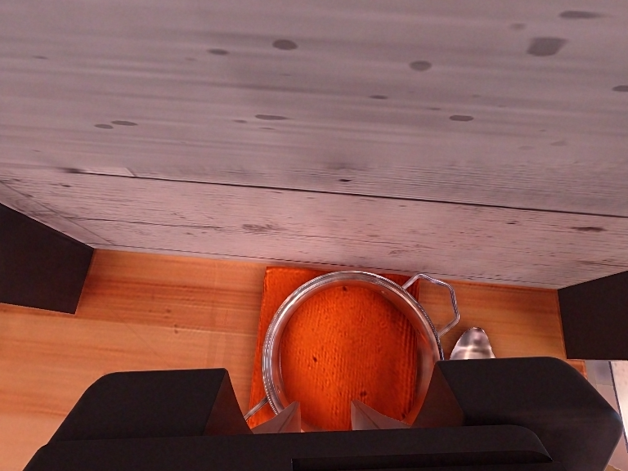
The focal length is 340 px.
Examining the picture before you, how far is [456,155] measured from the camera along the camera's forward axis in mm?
96

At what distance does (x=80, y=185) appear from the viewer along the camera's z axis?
0.458 ft

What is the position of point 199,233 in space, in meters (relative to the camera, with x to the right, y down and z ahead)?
(-0.062, -0.001, 0.186)

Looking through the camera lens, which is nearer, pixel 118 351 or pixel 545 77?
pixel 545 77

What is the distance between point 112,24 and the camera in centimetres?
6.6

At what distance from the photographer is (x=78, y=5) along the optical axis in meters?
0.062

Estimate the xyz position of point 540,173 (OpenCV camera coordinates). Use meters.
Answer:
(0.066, -0.018, 0.101)

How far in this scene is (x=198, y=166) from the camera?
115 mm

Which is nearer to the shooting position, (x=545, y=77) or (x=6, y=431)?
(x=545, y=77)

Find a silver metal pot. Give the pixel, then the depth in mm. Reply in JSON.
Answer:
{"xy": [272, 349], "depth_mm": 190}

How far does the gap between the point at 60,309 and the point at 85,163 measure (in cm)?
14.1

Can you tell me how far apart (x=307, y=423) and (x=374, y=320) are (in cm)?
7.2

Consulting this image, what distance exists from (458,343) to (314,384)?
9.3 centimetres

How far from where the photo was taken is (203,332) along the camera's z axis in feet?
0.734

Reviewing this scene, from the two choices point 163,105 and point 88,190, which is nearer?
point 163,105

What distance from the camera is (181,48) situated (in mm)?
70

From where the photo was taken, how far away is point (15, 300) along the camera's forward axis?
0.181 m

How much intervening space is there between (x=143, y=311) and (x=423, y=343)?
0.592ft
